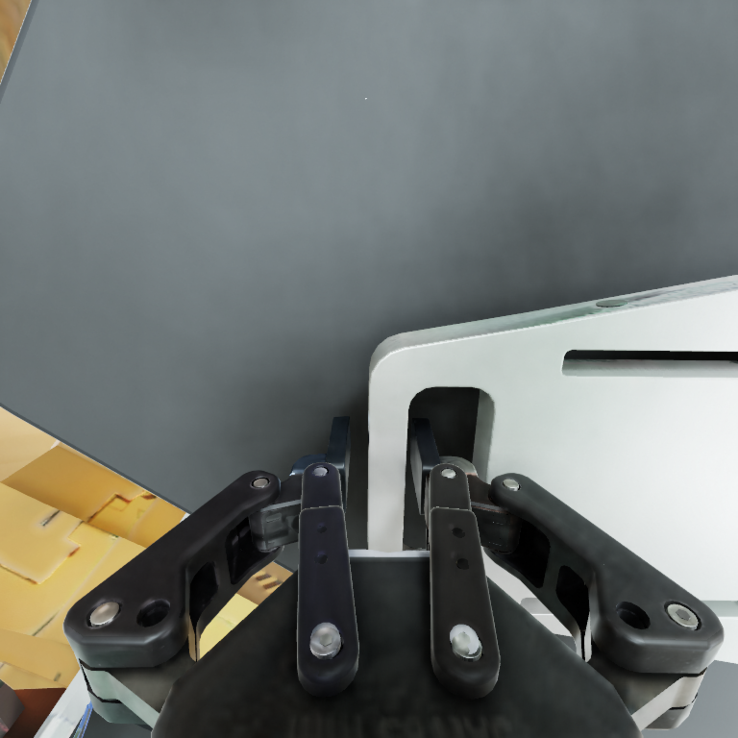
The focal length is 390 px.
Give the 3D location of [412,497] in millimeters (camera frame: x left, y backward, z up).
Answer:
(-23, -201, -67)

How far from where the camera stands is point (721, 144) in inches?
5.83

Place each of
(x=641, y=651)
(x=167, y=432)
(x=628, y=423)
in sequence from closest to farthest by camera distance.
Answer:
(x=641, y=651) → (x=628, y=423) → (x=167, y=432)

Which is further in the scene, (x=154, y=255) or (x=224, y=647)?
(x=154, y=255)

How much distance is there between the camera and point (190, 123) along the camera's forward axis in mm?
148

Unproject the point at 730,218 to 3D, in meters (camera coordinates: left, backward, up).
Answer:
(-0.146, -0.156, 0.061)

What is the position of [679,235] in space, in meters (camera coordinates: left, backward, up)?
(-0.128, -0.159, 0.055)

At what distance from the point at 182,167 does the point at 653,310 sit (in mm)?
178

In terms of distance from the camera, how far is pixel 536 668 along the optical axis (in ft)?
0.236

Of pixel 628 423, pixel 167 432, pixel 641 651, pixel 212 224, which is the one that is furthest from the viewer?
pixel 167 432

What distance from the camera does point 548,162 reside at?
151 mm

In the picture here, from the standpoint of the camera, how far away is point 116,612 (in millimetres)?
80

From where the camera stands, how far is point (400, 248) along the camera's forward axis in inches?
6.36

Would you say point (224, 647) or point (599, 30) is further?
point (599, 30)

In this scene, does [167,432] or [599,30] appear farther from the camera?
[167,432]

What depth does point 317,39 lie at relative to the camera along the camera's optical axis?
0.139m

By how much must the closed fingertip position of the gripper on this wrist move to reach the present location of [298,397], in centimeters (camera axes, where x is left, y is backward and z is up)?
(3.9, -1.2, 1.7)

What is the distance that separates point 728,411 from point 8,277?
0.288 metres

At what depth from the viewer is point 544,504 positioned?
0.111 metres

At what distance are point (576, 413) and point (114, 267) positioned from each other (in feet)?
0.632

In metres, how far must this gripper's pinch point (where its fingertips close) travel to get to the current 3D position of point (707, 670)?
0.266

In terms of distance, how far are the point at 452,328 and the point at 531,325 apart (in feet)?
0.089

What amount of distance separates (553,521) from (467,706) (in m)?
0.053

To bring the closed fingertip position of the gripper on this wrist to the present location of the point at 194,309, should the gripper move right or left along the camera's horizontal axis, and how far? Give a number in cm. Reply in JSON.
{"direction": "left", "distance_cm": 8.2}

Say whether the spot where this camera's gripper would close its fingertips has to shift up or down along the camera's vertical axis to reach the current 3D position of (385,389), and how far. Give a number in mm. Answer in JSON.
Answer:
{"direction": "up", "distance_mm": 23}

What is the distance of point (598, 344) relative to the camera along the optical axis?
127 mm

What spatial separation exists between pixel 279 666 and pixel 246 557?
53mm
